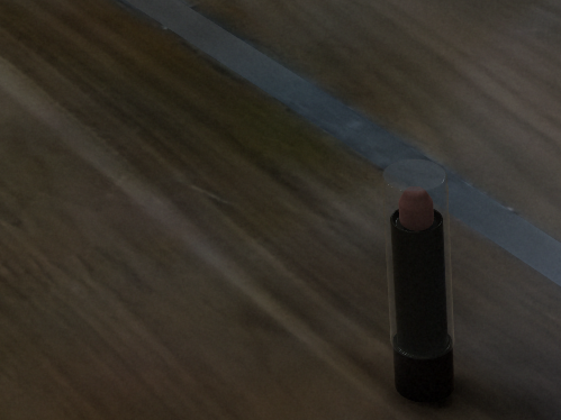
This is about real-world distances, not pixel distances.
1. What's the as-the-crow-flies distance from the point at <331, 238> to the point at <305, 258>?
The 3D distance between the point at <331, 238> and the point at <305, 258> comes to 0.015 m.
2. Determine whether the black cylinder @ <417, 385> is located at a distance greater than 0.4 m from the camera.
yes
3. Judging by depth only, is the point at <277, 61> nearer to the viewer than the point at <331, 238>?
no
4. i need the depth for the point at <343, 35>
From the viewpoint of this photo, the point at <343, 35> is 0.851 m away.
5. If I'm looking through this camera, how far away is the point at <305, 258>?
As far as I can tell, the point at <305, 258> is 0.711 m from the camera.
